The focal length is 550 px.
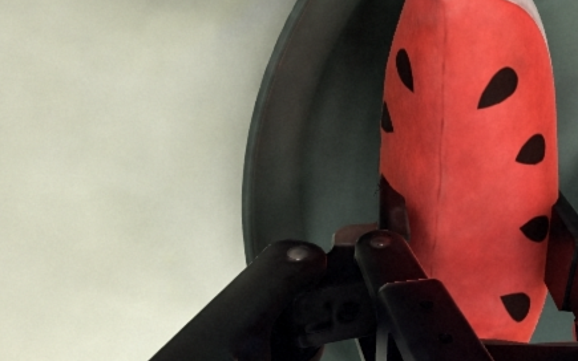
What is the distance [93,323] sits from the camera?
0.23m

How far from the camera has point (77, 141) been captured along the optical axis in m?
0.20

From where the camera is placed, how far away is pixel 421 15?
0.13 meters

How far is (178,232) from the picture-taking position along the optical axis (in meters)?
0.21

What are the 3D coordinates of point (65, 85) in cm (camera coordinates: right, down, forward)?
(-7.4, -3.3, 19.6)

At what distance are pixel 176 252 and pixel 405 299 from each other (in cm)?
13.3

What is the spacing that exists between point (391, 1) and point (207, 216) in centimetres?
10.0

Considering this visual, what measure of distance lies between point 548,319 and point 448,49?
0.414 ft

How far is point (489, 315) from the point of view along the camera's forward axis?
142 mm

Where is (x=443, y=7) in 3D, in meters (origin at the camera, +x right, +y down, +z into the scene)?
(0.035, -0.040, 0.119)

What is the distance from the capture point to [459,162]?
13.3 cm

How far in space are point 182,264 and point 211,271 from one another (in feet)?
0.04

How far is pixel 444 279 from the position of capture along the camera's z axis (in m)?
0.14

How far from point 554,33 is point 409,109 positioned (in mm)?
64

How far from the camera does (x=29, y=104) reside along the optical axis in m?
0.20

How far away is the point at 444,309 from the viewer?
0.09m

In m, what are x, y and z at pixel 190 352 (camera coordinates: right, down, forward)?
(-0.015, 0.027, 0.093)
